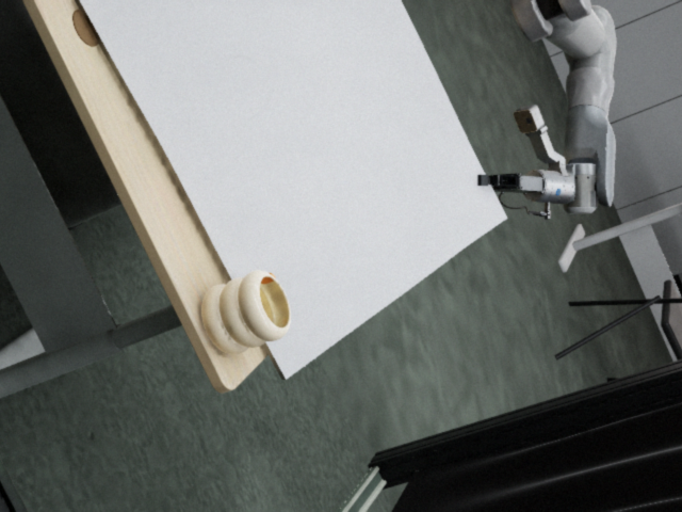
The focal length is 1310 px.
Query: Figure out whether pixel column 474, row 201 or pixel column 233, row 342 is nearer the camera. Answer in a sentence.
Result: For pixel column 233, row 342 versus pixel column 474, row 201, closer to the camera is pixel column 233, row 342.
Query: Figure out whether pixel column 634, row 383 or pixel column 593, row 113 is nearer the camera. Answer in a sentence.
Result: For pixel column 593, row 113 versus pixel column 634, row 383, closer to the camera is pixel column 593, row 113.
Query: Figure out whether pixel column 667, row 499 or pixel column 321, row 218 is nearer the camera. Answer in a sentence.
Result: For pixel column 321, row 218 versus pixel column 667, row 499, closer to the camera is pixel column 321, row 218.
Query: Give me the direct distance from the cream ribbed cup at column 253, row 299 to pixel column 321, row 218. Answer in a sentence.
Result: The distance separating the cream ribbed cup at column 253, row 299 and pixel column 321, row 218 is roughly 0.9 feet.
